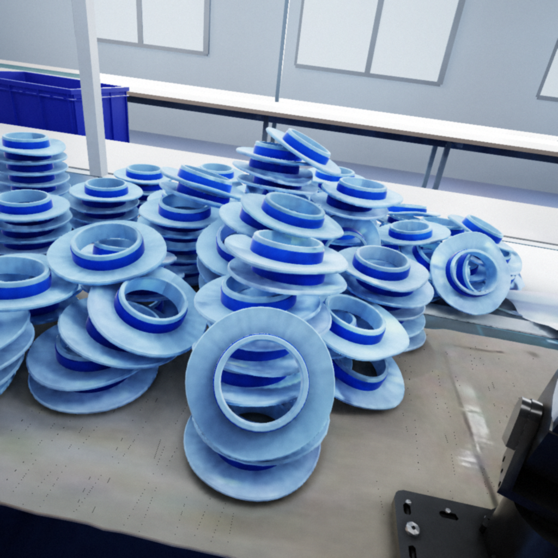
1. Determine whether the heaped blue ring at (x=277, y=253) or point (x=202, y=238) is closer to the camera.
heaped blue ring at (x=277, y=253)
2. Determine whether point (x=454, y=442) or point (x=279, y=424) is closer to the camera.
point (x=279, y=424)
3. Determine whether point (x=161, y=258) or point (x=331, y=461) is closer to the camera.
point (x=331, y=461)
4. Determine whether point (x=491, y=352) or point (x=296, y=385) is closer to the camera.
point (x=296, y=385)
